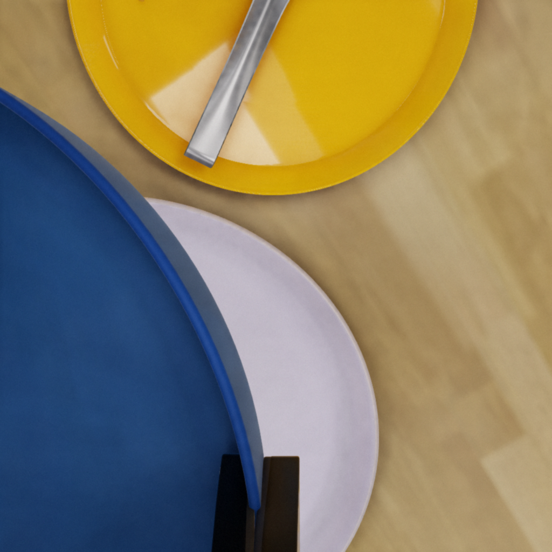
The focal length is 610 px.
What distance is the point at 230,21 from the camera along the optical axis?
0.893ft

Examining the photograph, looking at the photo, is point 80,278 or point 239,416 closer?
point 239,416

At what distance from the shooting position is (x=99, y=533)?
138 millimetres

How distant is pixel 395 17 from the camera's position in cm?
27.4

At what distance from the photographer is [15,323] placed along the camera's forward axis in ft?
0.437

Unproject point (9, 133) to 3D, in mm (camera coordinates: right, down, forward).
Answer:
(-54, -29, 125)

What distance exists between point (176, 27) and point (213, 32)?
1.7 cm

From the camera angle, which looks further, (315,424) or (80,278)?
(315,424)

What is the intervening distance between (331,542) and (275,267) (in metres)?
0.148

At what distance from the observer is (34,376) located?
0.134 meters

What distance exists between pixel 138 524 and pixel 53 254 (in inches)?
2.43

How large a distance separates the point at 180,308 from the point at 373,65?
0.646ft

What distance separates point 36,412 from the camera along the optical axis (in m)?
0.136

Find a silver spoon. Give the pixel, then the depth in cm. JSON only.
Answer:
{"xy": [221, 113], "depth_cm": 26.3}

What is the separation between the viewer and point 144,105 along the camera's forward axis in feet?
0.915

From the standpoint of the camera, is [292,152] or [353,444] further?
[353,444]

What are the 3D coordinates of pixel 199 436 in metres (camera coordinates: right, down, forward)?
(-0.016, 0.033, 0.126)

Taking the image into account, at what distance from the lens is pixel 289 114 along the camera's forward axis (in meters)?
0.282
